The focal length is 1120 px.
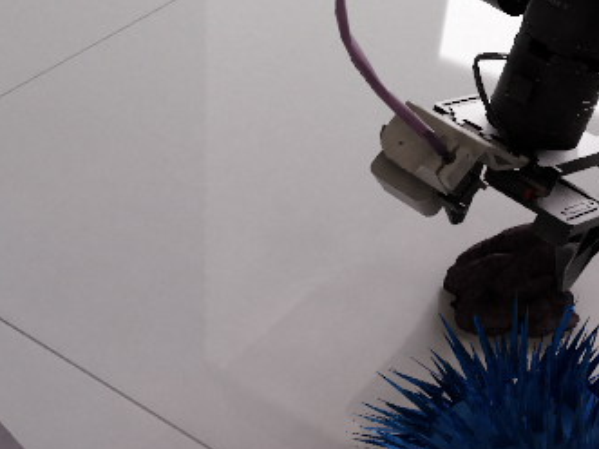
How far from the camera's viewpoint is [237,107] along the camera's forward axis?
96.6cm

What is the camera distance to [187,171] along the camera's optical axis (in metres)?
0.888

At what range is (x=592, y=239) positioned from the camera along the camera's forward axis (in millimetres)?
715

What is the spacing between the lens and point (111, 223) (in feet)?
2.721

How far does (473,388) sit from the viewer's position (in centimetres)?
20.8

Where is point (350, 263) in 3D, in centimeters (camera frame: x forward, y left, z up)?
(80.7, -3.5, -2.8)

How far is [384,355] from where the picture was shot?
2.404ft

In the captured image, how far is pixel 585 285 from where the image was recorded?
801 millimetres

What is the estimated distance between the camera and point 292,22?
109.0cm

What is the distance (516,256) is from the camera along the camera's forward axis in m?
0.765

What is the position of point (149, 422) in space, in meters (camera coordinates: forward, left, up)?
(0.673, 0.091, -0.120)

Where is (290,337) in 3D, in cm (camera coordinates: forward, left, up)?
(74.1, 0.6, -7.4)
